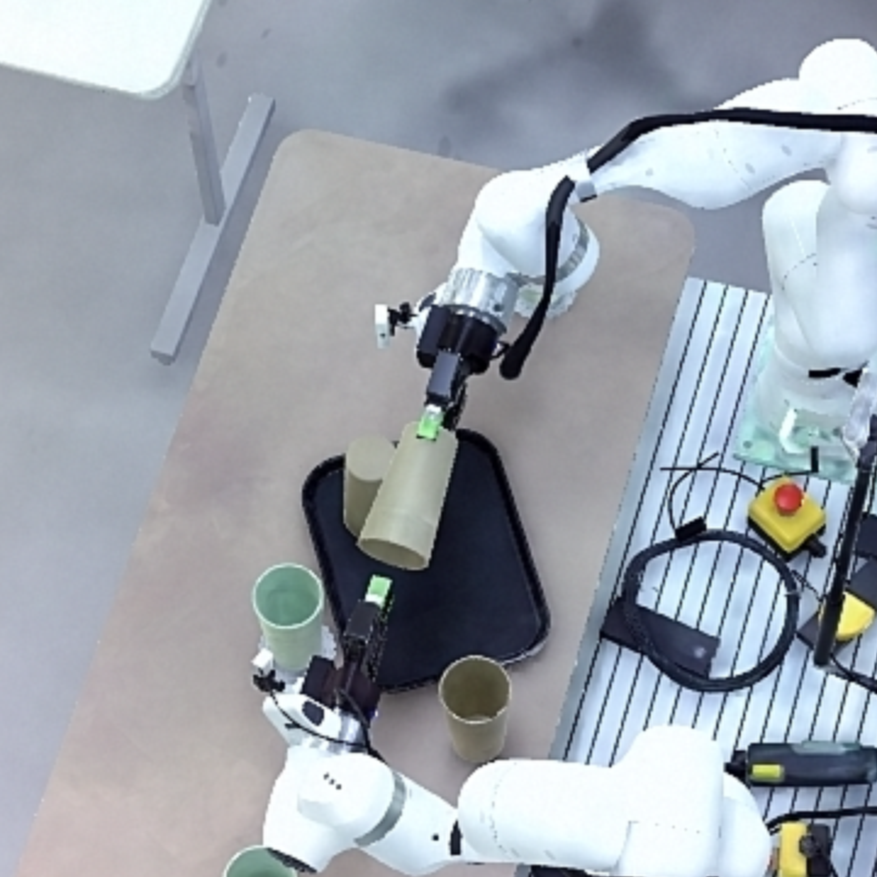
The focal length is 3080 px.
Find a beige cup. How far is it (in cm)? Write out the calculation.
Location: (415, 522)
Edges: (390, 565), (422, 438)
Apparent span = √((422 − 390)² + (565 − 438)²) = 131 px
Real span ≈ 15.8 cm
Depth = focal length × real span / apparent span = 3080 × 15.8 / 131 = 371.5 cm
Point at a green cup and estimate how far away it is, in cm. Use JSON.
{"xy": [295, 639], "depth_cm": 383.1}
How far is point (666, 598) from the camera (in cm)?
412.9
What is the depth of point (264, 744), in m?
3.897
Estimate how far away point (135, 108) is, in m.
5.441
